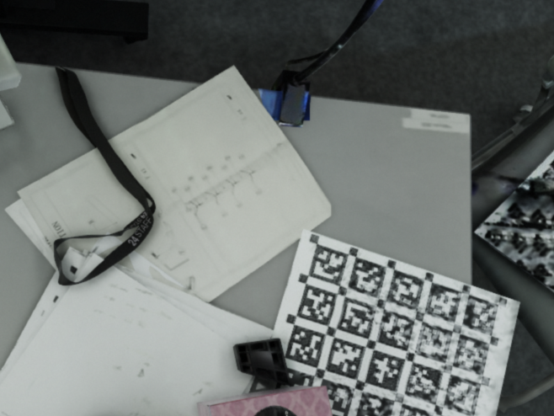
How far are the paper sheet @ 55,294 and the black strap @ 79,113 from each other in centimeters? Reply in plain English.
Measured in 3D, the distance from the paper sheet @ 55,294 to the black strap @ 79,113 is 20.1 centimetres.

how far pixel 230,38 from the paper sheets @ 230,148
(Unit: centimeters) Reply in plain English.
Straight-line distance, pixel 230,38 to the paper sheets @ 230,148: 89.2 centimetres.

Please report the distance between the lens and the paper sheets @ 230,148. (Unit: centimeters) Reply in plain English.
The distance between the lens and the paper sheets @ 230,148 is 87.8 centimetres.

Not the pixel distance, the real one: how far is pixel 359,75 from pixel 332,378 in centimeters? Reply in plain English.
The real-world distance between pixel 359,75 and pixel 332,378 is approximately 104.5 centimetres.

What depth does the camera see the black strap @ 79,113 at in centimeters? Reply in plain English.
From the viewpoint of this photo, the black strap @ 79,113 is 84.4 centimetres away.

